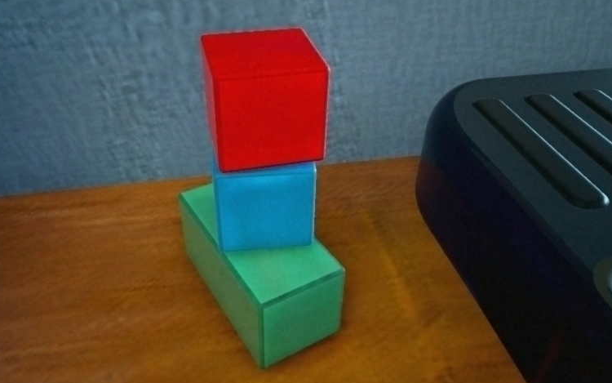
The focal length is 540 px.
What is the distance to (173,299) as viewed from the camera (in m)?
0.189

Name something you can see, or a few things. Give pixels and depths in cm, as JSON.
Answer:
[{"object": "red cube", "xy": [269, 129], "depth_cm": 14.2}, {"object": "green block", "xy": [290, 319], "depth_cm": 15.9}, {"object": "blue cube", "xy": [288, 211], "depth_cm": 15.8}]

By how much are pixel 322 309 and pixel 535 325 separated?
0.205 ft

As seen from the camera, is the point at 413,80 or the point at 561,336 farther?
the point at 413,80

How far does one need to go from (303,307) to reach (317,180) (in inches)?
3.82

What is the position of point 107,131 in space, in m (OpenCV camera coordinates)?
(-0.085, -0.026, 0.229)

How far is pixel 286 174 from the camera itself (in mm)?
150

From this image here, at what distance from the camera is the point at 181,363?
0.168 metres

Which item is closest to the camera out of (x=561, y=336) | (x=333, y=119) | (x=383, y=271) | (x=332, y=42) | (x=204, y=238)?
(x=561, y=336)

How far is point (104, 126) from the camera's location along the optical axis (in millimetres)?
228

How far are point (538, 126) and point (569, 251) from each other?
72 mm

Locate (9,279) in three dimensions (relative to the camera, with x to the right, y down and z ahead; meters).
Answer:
(-0.107, 0.032, 0.194)

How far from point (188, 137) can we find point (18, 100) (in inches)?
2.68

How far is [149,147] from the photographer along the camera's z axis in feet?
0.782

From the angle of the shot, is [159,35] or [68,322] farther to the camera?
[159,35]

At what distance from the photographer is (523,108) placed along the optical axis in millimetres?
218

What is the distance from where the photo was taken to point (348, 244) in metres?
0.214

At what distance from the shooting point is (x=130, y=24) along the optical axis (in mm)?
205
